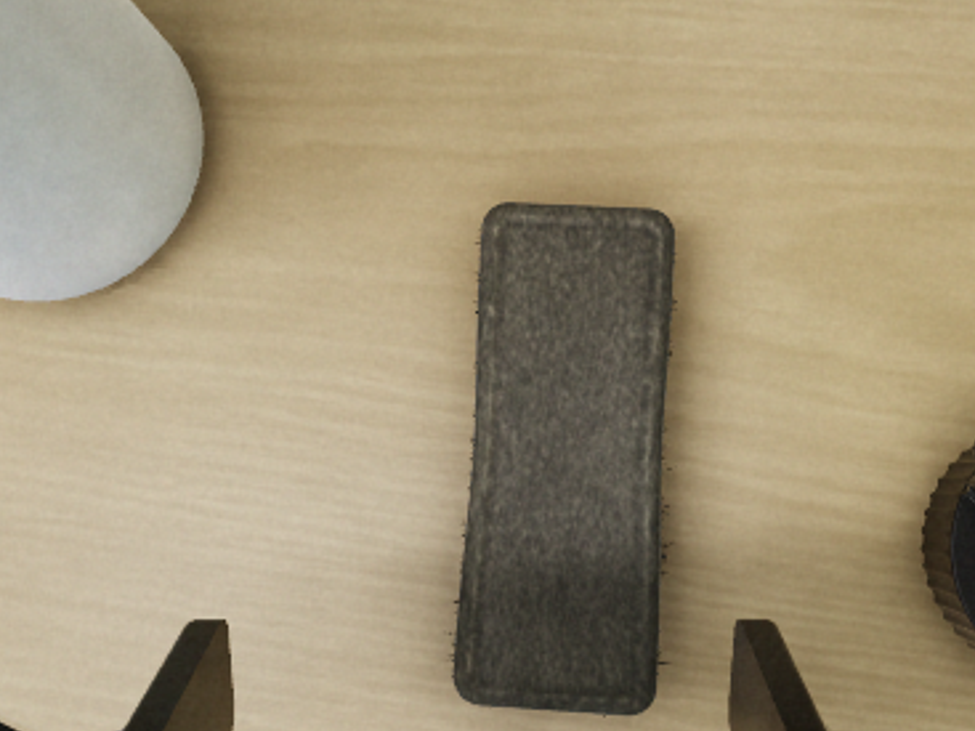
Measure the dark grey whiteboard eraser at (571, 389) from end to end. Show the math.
Physical span ≈ 12.5 cm
Edge pixels: (556, 711), (581, 204)
Span in the image = √((581 - 556)² + (711 - 204)²) = 508 px
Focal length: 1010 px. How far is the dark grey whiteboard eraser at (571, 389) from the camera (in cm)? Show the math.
Depth = focal length × physical span / span in the image = 1010 × 12.5 / 508 = 24.9 cm
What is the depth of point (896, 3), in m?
0.289
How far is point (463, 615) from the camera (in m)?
0.246
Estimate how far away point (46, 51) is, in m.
0.202
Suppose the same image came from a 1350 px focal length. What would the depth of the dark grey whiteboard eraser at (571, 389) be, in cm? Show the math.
Depth = focal length × physical span / span in the image = 1350 × 12.5 / 508 = 33.2 cm
